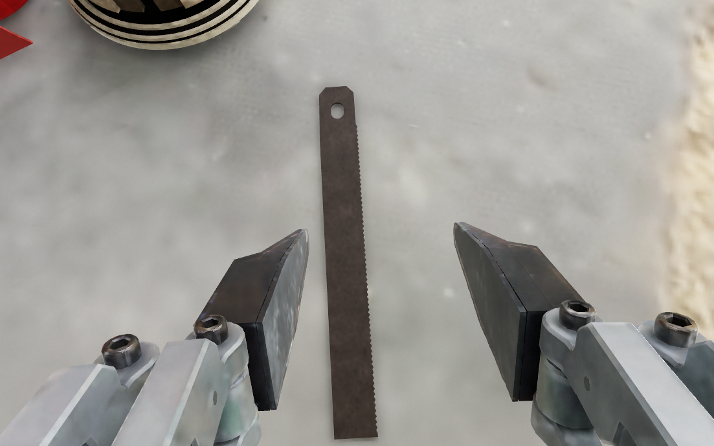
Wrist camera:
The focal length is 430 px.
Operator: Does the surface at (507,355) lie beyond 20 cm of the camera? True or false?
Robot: false
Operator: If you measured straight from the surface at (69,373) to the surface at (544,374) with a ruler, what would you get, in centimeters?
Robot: 6.9 cm
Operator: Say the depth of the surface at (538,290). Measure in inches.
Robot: 3.2 in
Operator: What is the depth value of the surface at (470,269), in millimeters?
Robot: 114 mm
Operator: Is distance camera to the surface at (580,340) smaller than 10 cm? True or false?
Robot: true
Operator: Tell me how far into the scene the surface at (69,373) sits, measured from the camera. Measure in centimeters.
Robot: 5.5 cm
